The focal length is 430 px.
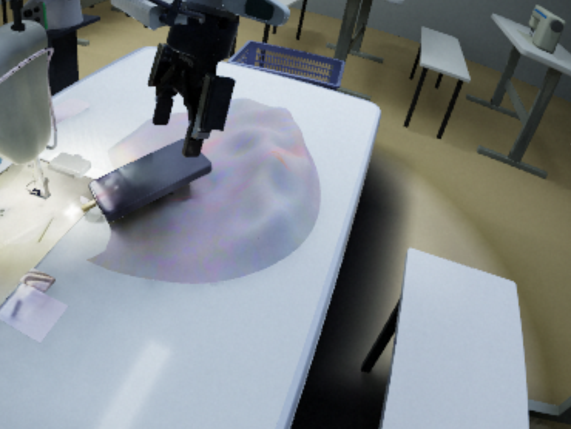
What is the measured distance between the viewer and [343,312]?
1384 mm

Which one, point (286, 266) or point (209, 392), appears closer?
point (209, 392)

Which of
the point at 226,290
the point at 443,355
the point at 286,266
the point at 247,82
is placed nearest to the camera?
the point at 226,290

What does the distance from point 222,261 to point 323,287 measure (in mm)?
113

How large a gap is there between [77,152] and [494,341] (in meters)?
0.865

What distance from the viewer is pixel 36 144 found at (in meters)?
0.426

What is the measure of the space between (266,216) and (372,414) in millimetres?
886

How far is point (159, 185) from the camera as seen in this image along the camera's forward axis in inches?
19.83

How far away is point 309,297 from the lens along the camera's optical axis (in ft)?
1.493

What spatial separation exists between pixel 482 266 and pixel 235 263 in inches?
59.33

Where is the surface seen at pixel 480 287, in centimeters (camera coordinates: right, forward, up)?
(45.9, 93.3, -17.2)

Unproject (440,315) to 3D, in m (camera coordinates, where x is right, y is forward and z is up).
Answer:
(0.326, 0.850, -0.213)

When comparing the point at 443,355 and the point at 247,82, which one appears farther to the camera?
the point at 247,82

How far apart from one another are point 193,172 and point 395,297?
1.129 m

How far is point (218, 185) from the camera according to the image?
1.817ft

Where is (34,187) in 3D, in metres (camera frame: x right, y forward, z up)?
(-0.337, 0.511, 0.037)

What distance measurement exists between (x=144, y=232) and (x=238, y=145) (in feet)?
0.649

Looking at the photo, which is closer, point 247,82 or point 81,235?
point 81,235

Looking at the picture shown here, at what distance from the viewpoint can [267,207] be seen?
495 millimetres

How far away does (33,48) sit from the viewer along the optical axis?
367mm

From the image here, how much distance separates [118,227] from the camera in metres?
0.483

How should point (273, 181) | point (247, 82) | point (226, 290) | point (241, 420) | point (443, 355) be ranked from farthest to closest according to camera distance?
point (247, 82) > point (443, 355) > point (273, 181) > point (226, 290) > point (241, 420)

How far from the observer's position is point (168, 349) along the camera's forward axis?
0.377m
